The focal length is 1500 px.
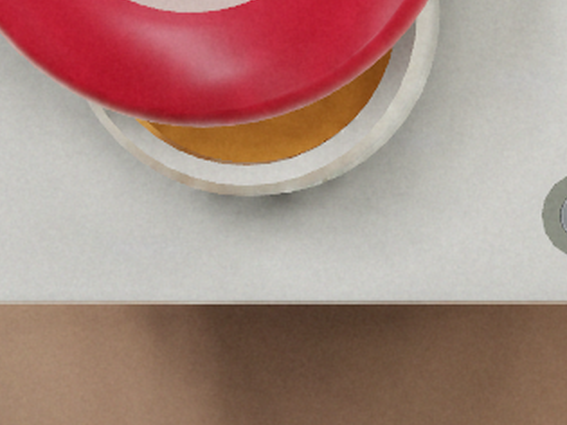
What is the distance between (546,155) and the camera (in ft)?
0.405

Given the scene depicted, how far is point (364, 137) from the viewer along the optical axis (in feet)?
0.369

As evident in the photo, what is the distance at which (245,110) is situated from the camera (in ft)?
0.354

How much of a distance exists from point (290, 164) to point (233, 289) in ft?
0.059

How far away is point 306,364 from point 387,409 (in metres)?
0.012

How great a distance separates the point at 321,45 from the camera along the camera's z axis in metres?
0.105

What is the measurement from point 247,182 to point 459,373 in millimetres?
87

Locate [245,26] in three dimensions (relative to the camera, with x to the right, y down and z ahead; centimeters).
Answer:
(-0.3, -1.3, 10.5)

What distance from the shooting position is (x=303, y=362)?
0.639 feet

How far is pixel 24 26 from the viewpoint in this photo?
4.22 inches

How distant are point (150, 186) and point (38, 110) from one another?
11 mm

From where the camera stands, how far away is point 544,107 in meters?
0.123

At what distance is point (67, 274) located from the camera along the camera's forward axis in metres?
0.128

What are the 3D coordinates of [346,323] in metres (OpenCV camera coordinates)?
(0.008, 0.014, 0.194)

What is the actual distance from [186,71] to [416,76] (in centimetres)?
1.8

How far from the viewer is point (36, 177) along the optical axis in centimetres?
12.7

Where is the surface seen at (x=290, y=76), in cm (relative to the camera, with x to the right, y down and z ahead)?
(0.1, -1.0, 10.6)
